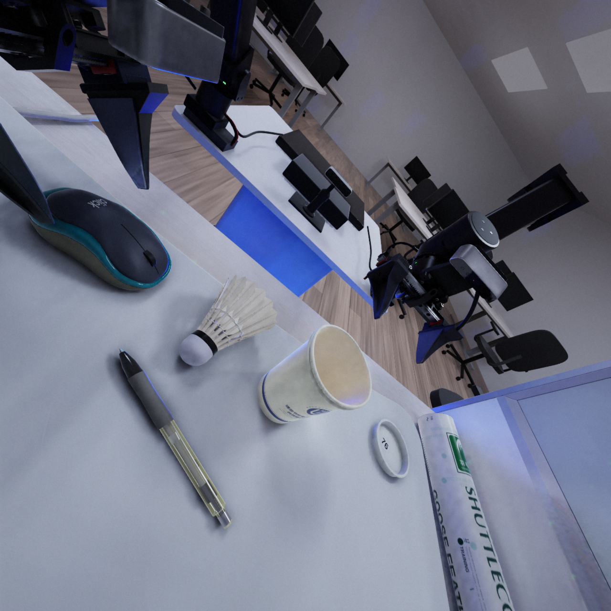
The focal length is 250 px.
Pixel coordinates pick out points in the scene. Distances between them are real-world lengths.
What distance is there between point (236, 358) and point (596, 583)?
1.828 ft

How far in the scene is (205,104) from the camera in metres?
0.502

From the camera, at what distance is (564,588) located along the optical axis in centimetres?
34.6

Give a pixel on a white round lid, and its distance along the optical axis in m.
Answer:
[387, 440], 0.336 m

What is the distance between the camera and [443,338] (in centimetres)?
35.3

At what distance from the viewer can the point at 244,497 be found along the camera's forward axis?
0.188 meters

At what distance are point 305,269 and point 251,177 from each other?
307 mm

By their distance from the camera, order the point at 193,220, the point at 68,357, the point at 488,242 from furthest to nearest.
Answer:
the point at 193,220, the point at 488,242, the point at 68,357

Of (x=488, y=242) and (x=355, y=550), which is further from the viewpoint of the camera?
(x=488, y=242)

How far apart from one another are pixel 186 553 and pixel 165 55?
26.5cm

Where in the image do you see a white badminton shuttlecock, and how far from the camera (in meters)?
[232, 302], 0.221 meters

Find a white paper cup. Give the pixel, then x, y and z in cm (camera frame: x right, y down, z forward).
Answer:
[341, 380], at (3.4, 7.2, 24.0)

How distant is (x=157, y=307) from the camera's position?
218 mm

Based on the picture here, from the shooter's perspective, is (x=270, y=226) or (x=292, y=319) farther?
(x=270, y=226)

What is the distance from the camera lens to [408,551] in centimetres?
26.6

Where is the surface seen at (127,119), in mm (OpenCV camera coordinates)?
(-139, -145, 196)

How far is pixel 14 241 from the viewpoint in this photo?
17.3cm

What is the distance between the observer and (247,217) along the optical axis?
724 mm

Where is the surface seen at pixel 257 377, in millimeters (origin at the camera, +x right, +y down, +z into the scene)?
(-48, 71, 250)

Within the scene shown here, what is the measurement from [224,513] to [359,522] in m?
0.149
